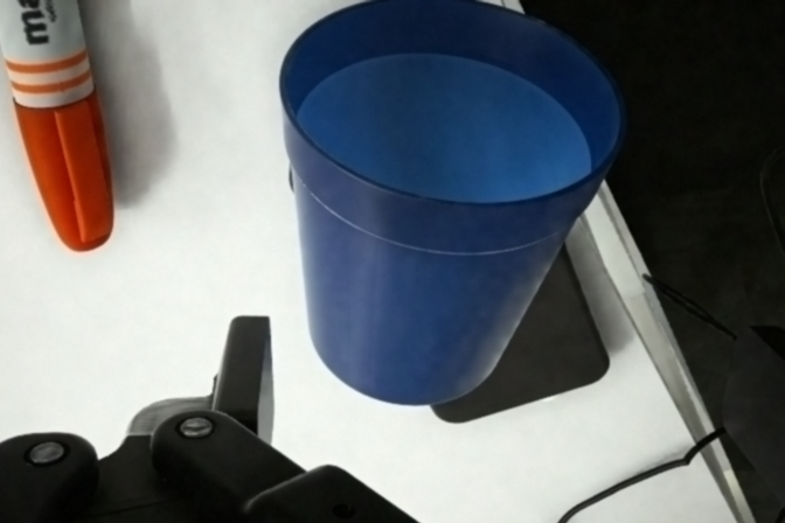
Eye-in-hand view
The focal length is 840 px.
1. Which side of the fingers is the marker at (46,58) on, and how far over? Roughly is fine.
left: 10 centimetres
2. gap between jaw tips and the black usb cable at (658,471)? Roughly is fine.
22 centimetres
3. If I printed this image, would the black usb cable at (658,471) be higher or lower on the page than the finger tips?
lower
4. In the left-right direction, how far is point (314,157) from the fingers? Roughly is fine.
left: 4 centimetres
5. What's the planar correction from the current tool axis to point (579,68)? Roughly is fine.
right: 3 centimetres, up: 5 centimetres
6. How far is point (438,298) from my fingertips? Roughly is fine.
2 centimetres
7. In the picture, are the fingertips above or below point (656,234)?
below
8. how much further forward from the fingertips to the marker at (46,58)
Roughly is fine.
6 centimetres
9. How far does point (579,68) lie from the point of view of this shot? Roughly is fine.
20 centimetres
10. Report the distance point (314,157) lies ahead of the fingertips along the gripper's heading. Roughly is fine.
1 centimetre
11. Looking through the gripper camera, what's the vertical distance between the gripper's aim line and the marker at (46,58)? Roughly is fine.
up: 5 centimetres
